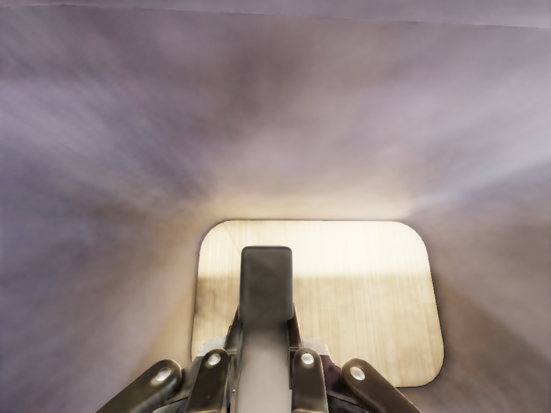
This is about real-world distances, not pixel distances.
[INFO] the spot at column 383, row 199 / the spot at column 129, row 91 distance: 19.1 centimetres
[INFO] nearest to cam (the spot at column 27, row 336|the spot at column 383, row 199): the spot at column 27, row 336
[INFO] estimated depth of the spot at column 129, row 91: 6.8 centimetres
